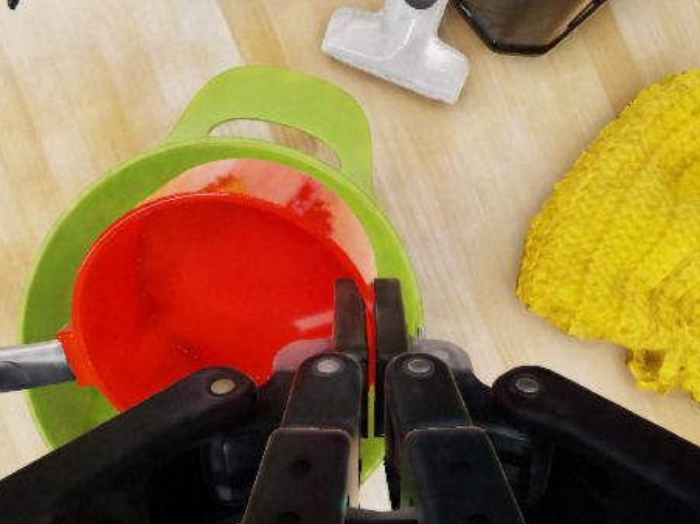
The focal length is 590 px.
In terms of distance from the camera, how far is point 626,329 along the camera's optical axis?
334 mm

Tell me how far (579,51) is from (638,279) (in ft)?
0.50

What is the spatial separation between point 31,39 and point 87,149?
0.07m

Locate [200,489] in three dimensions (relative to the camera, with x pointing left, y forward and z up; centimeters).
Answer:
(2.8, 11.0, -4.2)

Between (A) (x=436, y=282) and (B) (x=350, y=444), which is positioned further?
(A) (x=436, y=282)

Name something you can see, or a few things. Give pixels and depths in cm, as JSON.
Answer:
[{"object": "bag clip", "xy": [391, 45], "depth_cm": 35.3}, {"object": "yellow knitted cloth", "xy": [693, 239], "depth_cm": 33.5}]

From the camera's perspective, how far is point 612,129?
1.181 feet

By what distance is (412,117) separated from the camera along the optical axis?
37.7 centimetres

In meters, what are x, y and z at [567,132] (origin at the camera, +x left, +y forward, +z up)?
(-0.140, 0.382, 0.083)

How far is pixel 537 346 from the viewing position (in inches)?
14.72

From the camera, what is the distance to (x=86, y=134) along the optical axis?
36.4cm

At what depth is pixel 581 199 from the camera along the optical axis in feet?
1.13

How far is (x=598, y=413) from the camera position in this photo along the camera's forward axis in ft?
0.31

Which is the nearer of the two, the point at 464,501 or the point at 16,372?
the point at 464,501

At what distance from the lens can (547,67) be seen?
384 millimetres

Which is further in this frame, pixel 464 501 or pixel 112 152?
pixel 112 152

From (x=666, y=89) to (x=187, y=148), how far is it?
278mm
